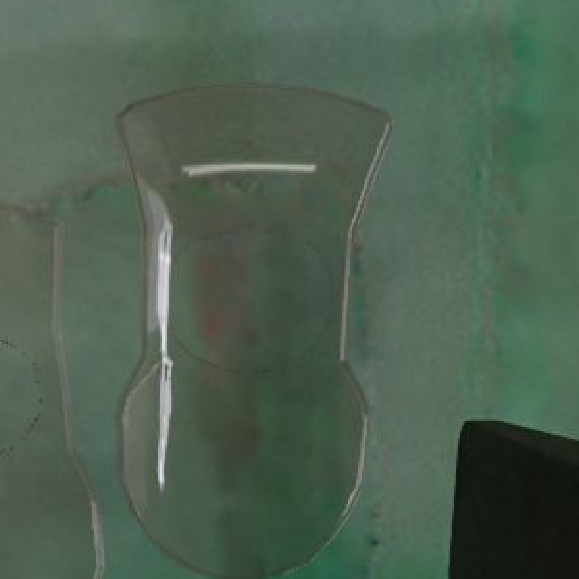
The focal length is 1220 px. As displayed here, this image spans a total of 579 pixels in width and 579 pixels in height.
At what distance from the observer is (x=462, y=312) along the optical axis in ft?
0.63

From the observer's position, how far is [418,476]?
0.20 m

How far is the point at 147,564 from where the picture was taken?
204mm

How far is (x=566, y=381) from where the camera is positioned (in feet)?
0.64

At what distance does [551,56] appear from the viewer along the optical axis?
6.98 inches

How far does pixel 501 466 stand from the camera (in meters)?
0.07

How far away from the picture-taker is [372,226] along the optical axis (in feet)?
0.61

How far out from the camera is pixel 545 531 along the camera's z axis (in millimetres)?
67

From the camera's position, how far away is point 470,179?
184 millimetres
